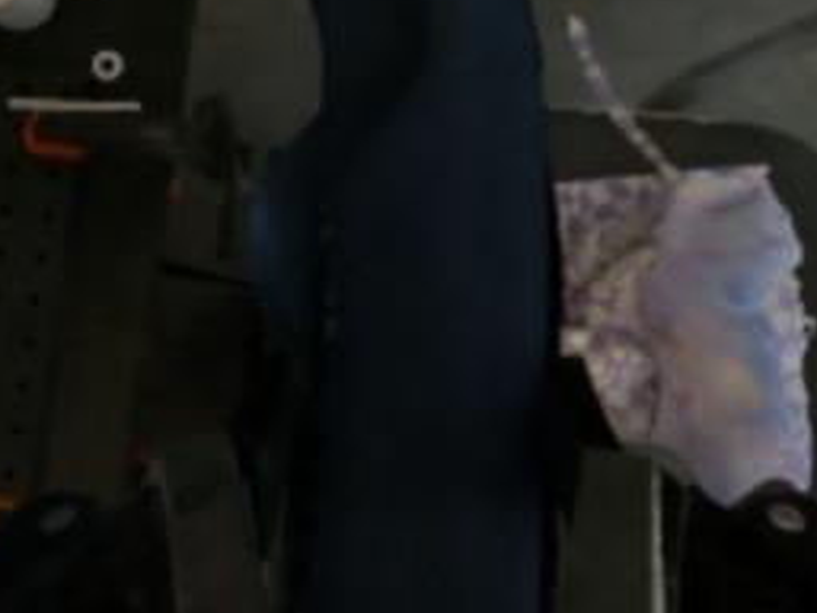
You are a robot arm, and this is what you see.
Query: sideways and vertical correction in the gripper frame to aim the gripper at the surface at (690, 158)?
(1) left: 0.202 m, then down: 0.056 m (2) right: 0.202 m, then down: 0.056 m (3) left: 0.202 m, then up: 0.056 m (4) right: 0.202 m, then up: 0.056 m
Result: (2)
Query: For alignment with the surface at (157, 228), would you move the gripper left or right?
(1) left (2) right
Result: (1)
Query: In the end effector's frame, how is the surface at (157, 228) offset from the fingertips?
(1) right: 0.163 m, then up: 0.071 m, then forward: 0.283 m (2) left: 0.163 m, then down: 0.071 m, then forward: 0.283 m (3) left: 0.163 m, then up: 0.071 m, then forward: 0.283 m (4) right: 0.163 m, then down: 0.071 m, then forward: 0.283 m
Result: (2)
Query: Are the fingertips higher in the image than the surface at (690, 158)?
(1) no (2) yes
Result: (1)
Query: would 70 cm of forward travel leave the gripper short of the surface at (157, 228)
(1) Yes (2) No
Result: (2)
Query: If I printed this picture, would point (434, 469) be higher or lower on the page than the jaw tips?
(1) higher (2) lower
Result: (2)
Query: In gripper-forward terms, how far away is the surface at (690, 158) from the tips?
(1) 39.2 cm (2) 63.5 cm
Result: (1)
